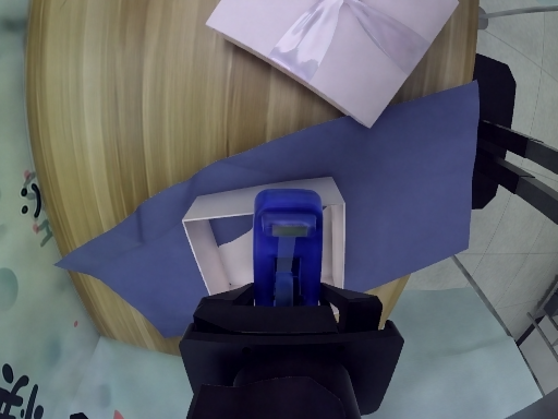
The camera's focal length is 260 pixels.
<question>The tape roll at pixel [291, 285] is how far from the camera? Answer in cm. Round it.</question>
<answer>Around 18 cm.</answer>
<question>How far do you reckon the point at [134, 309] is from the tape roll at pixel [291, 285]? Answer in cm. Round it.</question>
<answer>38 cm or so.</answer>
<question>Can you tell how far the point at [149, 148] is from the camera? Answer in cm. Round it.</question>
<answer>The camera is 27 cm from the point at [149, 148].</answer>
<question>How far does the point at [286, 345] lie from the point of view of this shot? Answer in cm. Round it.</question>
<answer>Estimated at 10 cm.</answer>
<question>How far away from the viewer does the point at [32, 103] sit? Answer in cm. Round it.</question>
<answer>Depth: 23 cm.</answer>
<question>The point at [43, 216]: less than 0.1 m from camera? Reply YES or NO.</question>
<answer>NO</answer>
